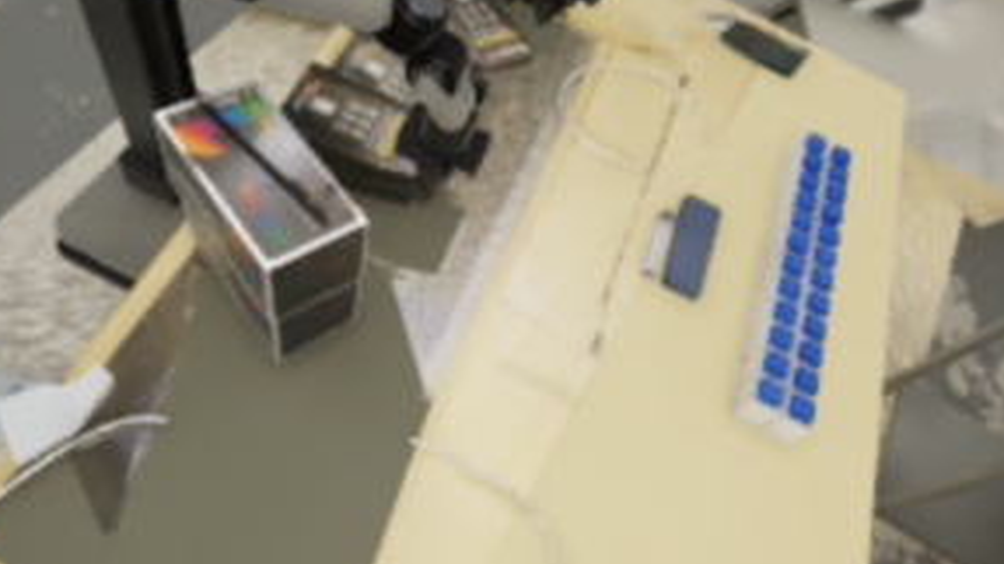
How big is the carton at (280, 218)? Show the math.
Physical span ≈ 21.5 cm
Edges: (193, 98), (332, 290)
Span in the image = √((332 - 193)² + (290 - 98)²) = 237 px
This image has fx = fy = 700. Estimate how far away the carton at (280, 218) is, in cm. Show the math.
Depth = focal length × physical span / span in the image = 700 × 21.5 / 237 = 63.5 cm
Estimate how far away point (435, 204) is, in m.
0.91
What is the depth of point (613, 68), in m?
1.10
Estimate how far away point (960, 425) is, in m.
1.82
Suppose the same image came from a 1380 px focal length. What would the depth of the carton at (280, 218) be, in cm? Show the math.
Depth = focal length × physical span / span in the image = 1380 × 21.5 / 237 = 125.2 cm
